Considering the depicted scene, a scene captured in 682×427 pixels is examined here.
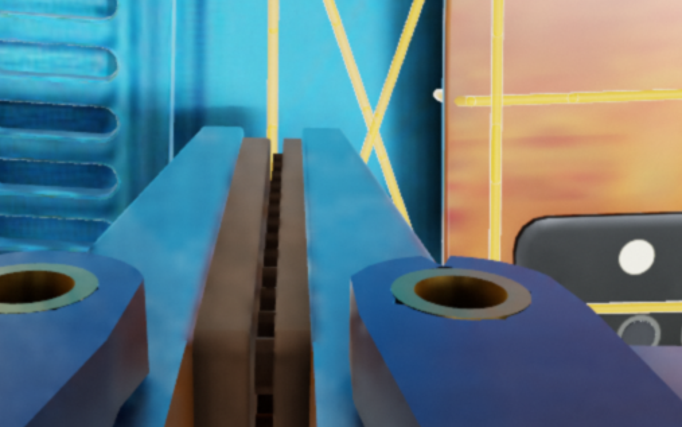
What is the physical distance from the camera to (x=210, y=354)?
0.048 m

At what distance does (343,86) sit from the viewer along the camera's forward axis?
0.384 feet

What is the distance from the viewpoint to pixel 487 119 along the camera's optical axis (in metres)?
0.108

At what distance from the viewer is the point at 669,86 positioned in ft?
0.361

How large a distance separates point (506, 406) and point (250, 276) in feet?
0.095

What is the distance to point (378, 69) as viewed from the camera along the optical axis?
117 mm

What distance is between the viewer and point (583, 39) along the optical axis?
107 millimetres

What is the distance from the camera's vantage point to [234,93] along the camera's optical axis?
0.116m

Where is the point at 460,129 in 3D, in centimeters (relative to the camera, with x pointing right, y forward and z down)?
(1.4, 10.8, -1.0)

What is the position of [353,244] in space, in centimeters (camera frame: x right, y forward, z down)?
(0.1, 6.1, 0.2)

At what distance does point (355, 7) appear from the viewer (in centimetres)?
11.5

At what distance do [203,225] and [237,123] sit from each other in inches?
2.14

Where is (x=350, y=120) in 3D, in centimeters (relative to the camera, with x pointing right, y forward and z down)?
(0.1, 11.8, -1.2)

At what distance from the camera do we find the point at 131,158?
11.3 centimetres

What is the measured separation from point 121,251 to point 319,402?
0.023m
